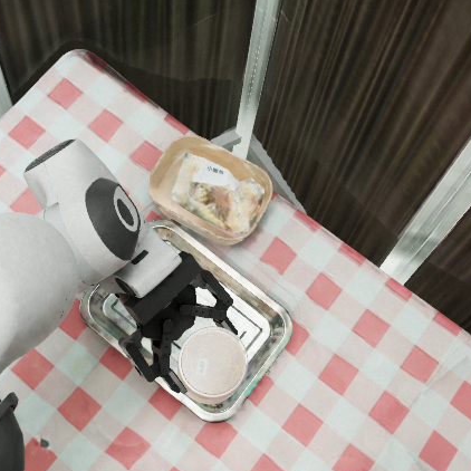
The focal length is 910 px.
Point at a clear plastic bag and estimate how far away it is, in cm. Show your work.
Pixel: (209, 194)
Edge pixels: (205, 222), (228, 169)
Size in pixels = sqrt((228 - 205)^2 + (222 - 169)^2) = 58 px
Actual size ≈ 8.0 cm
Depth = focal length * actual size / size in pixels = 910 * 8.0 / 58 = 125.5 cm
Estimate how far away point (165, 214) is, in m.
1.291
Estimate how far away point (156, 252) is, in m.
1.012
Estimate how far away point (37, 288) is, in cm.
64.2
